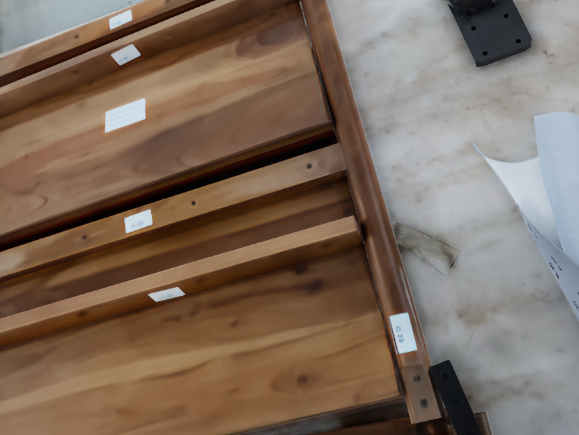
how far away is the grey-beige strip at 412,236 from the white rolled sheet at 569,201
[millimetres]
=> Estimated: 164 mm.
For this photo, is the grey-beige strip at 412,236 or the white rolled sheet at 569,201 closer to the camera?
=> That would be the white rolled sheet.
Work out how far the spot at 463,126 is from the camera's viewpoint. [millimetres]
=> 641 mm from the camera.
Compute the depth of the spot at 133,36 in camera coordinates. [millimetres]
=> Estimated at 774 mm.
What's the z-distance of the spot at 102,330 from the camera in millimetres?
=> It's about 665 mm away.
